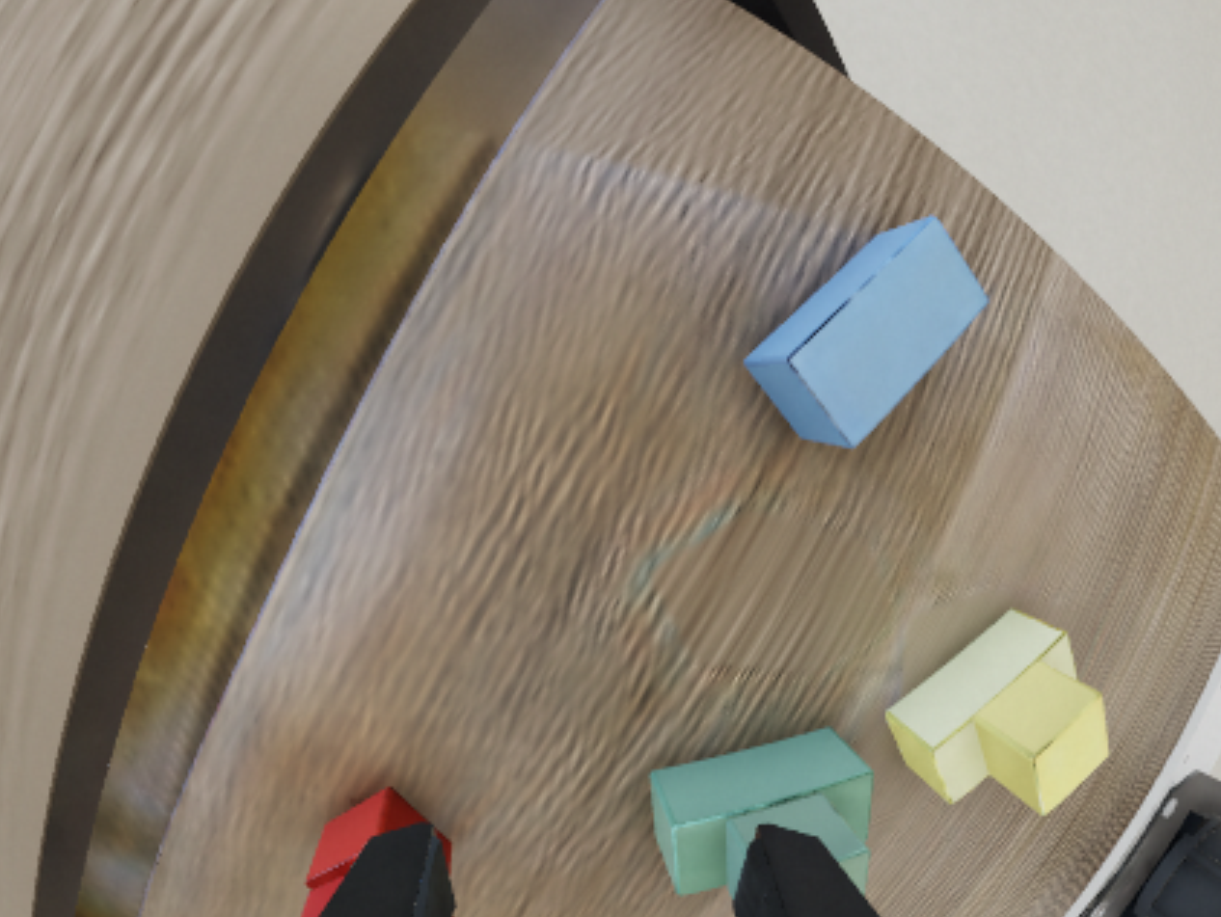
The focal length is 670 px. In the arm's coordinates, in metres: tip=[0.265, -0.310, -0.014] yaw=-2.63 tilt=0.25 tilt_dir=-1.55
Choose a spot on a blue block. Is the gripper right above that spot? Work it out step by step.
Blue block: pixel (930, 293)
Where the gripper would land: (555, 678)
Offset right in the picture: about 0.093 m
Offset up in the picture: about 0.105 m
Picture right, in the arm's axes = (cos(yaw), sin(yaw)) = (cos(-2.63), sin(-2.63)) = (-0.872, -0.490)
Picture up, in the arm's axes = (-sin(yaw), cos(yaw)) = (0.490, -0.872)
Move = offset right * picture right + offset up * picture up = 0.093 * (-0.872, -0.490) + 0.105 * (0.490, -0.872) = (-0.030, -0.137) m
Goal = tip + move = (0.265, -0.310) + (-0.030, -0.137) = (0.235, -0.447) m
Length of the move = sqrt((-0.030)^2 + (-0.137)^2) = 0.140 m
Lined up (within 0.02 m)? 0.140 >= 0.02, so no
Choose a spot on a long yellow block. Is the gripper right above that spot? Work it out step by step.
Long yellow block: pixel (947, 724)
Where the gripper would land: (555, 678)
Offset right in the picture: about 0.115 m
Offset up in the picture: about -0.021 m
Picture right, in the arm's axes = (cos(yaw), sin(yaw)) = (cos(-2.63), sin(-2.63)) = (-0.872, -0.490)
Picture up, in the arm's axes = (-sin(yaw), cos(yaw)) = (0.490, -0.872)
Move = offset right * picture right + offset up * picture up = 0.115 * (-0.872, -0.490) + (-0.021) * (0.490, -0.872) = (-0.111, -0.038) m
Goal = tip + move = (0.265, -0.310) + (-0.111, -0.038) = (0.154, -0.348) m
Length of the move = sqrt((-0.111)^2 + (-0.038)^2) = 0.117 m
Lined up (within 0.02 m)? 0.117 >= 0.02, so no
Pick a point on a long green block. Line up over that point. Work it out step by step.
Long green block: pixel (698, 805)
Where the gripper would land: (555, 678)
Offset right in the picture: about 0.036 m
Offset up in the picture: about -0.033 m
Picture right, in the arm's axes = (cos(yaw), sin(yaw)) = (cos(-2.63), sin(-2.63)) = (-0.872, -0.490)
Picture up, in the arm's axes = (-sin(yaw), cos(yaw)) = (0.490, -0.872)
Move = offset right * picture right + offset up * picture up = 0.036 * (-0.872, -0.490) + (-0.033) * (0.490, -0.872) = (-0.048, 0.011) m
Goal = tip + move = (0.265, -0.310) + (-0.048, 0.011) = (0.217, -0.299) m
Length of the move = sqrt((-0.048)^2 + 0.011^2) = 0.049 m
Lined up already (within 0.02 m)? 0.049 >= 0.02, so no
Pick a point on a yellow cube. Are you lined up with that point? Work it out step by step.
Yellow cube: pixel (1019, 736)
Where the gripper would land: (555, 678)
Offset right in the picture: about 0.122 m
Offset up in the picture: about -0.015 m
Picture right, in the arm's axes = (cos(yaw), sin(yaw)) = (cos(-2.63), sin(-2.63)) = (-0.872, -0.490)
Picture up, in the arm's axes = (-sin(yaw), cos(yaw)) = (0.490, -0.872)
Move = offset right * picture right + offset up * picture up = 0.122 * (-0.872, -0.490) + (-0.015) * (0.490, -0.872) = (-0.114, -0.047) m
Goal = tip + move = (0.265, -0.310) + (-0.114, -0.047) = (0.151, -0.357) m
Length of the move = sqrt((-0.114)^2 + (-0.047)^2) = 0.123 m
Lined up (within 0.02 m)? 0.123 >= 0.02, so no
